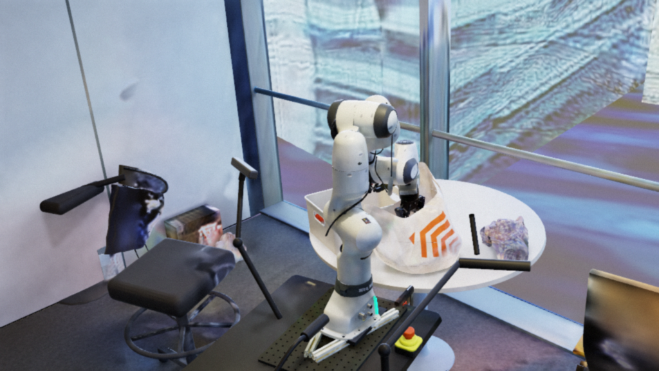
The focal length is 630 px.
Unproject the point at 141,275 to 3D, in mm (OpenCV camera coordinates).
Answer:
(-779, 374, 2600)

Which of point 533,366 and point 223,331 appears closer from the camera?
point 533,366

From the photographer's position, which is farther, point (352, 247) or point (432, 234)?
point (432, 234)

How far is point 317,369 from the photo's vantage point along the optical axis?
6.196ft

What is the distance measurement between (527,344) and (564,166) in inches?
36.33

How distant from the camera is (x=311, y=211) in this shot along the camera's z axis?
2.642m

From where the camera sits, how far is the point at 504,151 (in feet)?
9.845

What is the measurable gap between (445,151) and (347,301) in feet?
5.383

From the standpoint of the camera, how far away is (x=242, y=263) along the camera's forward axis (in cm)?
398.8

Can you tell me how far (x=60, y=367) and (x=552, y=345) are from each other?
2448 millimetres

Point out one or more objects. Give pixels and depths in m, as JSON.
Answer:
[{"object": "seat", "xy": [165, 290], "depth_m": 2.483}, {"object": "purple material", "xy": [506, 238], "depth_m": 2.385}]

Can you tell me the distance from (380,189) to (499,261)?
69.7cm

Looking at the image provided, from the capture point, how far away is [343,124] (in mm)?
1877

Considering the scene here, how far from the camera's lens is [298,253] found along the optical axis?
13.338 feet

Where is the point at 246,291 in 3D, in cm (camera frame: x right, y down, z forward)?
(-49.0, 62.2, 369.2)

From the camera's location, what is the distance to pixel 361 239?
1.854 metres

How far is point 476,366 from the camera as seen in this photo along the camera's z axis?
2979mm
